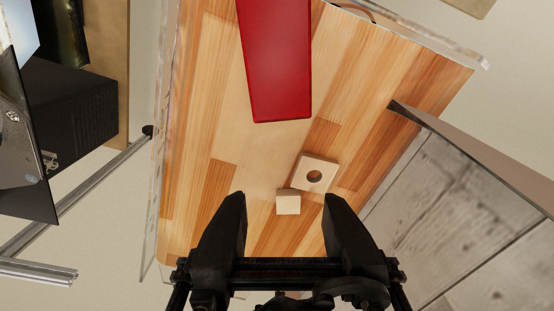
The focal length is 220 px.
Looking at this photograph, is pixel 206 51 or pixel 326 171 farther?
pixel 326 171

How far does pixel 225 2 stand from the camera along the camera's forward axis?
0.170 metres

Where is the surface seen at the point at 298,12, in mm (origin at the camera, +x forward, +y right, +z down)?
(87, 9, -58)

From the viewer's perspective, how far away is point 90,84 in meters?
0.487

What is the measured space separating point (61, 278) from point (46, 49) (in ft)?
1.190

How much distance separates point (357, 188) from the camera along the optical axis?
0.865 ft

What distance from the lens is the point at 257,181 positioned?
0.850 feet

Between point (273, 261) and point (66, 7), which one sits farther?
point (66, 7)

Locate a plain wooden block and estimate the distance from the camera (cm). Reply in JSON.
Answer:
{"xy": [288, 204], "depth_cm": 25.7}

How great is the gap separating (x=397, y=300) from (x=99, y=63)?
2.362 ft

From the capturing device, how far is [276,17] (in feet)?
0.289

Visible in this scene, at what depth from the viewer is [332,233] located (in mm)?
108

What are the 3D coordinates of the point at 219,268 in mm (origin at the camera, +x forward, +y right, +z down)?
(84, -22, 44)

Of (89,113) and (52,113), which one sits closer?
(52,113)

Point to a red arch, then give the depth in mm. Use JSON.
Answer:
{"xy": [270, 67], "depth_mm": 98}

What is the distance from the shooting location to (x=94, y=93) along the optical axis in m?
0.483

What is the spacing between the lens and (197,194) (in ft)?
0.883

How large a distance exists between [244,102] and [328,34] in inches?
3.71

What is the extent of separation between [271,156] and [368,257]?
0.163m
